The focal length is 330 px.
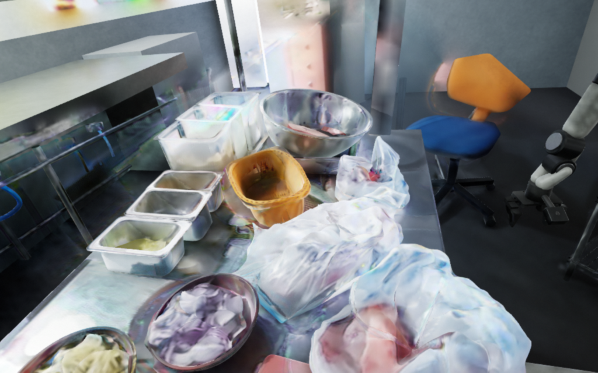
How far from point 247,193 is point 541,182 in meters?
0.771

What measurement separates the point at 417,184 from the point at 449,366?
53.4cm

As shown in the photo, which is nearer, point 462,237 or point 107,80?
point 107,80

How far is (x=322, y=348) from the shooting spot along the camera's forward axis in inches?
17.29

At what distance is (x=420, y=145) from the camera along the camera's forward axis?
3.281 ft

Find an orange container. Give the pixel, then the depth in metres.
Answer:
(268, 189), 0.855 metres

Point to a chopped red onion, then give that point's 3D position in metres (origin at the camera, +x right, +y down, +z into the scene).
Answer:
[205, 317], at (-0.142, 0.201, 0.512)

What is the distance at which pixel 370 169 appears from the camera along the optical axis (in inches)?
31.32

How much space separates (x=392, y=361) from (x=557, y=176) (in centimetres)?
75.0

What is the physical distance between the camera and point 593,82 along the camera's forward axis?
30.48 inches

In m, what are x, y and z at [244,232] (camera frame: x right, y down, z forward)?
(-0.120, 0.101, 0.737)

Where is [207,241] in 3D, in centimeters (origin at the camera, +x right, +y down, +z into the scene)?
(-19.7, 11.9, 72.3)

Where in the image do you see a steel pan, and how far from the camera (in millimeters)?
(170, 230), 685 millimeters

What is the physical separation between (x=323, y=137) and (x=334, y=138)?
2.6 cm

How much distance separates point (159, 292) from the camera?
2.011 feet

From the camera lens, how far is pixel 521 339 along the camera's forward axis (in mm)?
369

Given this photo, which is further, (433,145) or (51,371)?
(433,145)

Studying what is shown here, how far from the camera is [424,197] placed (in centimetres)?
77.8

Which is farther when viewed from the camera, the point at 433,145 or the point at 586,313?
the point at 433,145

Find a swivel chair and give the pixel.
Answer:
[459, 136]

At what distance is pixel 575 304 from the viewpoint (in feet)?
4.519
